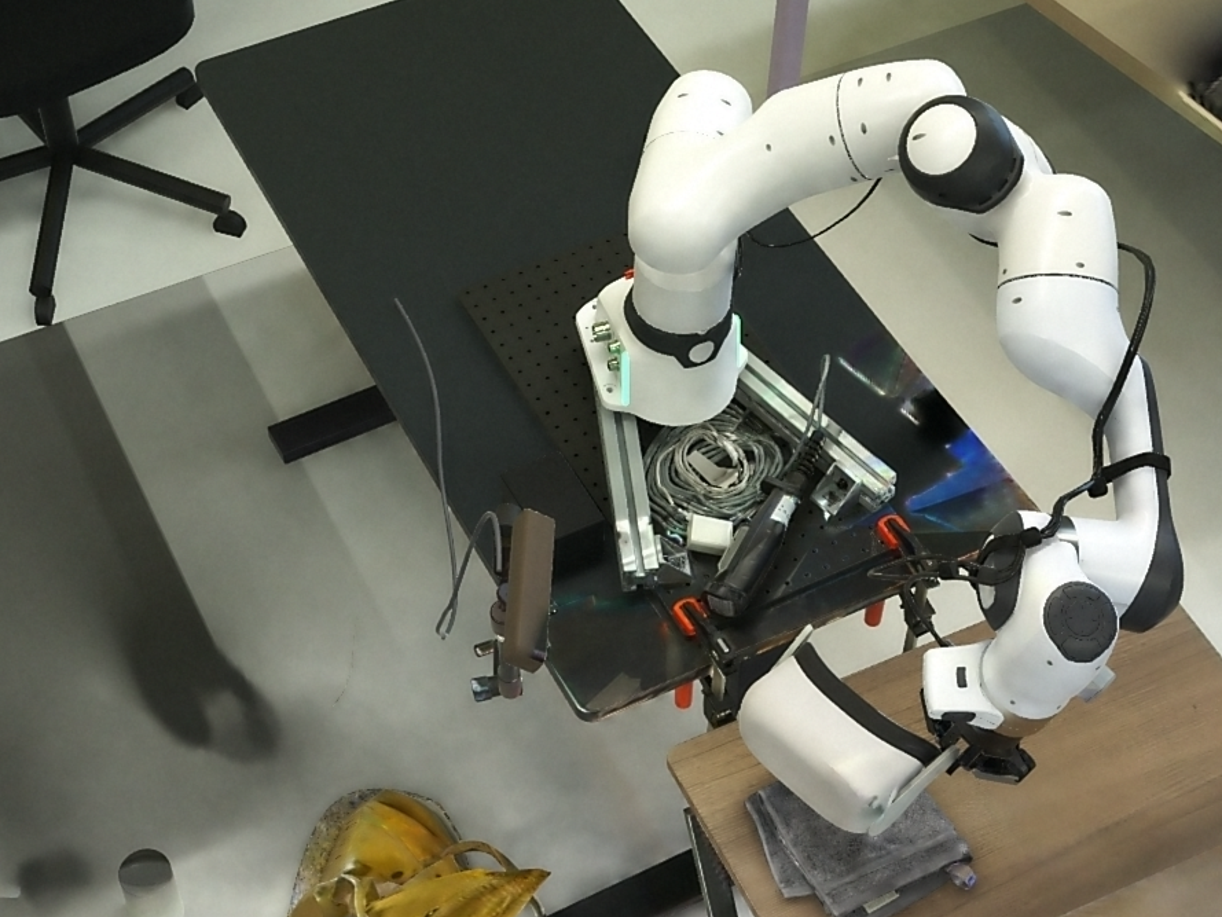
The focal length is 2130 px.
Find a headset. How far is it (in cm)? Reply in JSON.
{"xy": [777, 716], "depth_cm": 212.1}
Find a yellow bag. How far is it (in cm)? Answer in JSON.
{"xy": [413, 894], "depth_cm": 268.9}
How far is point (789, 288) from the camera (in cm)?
269.6
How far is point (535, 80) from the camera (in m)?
2.949
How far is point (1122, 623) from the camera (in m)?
1.936
